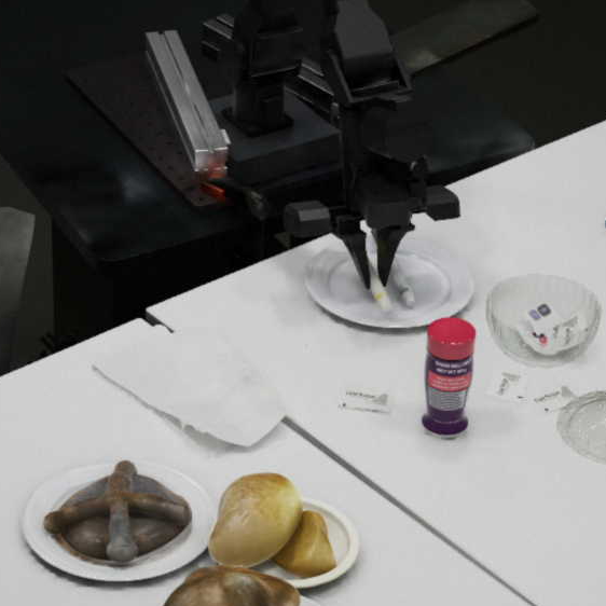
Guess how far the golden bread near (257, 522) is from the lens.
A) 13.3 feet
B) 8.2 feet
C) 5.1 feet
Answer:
B) 8.2 feet
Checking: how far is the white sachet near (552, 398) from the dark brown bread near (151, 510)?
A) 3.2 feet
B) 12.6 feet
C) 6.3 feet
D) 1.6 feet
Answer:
D) 1.6 feet
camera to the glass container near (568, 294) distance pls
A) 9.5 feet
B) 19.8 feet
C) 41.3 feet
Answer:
A) 9.5 feet
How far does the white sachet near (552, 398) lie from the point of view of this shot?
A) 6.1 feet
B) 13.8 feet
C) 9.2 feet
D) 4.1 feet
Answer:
C) 9.2 feet
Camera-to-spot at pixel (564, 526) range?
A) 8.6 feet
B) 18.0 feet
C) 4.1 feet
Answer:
A) 8.6 feet
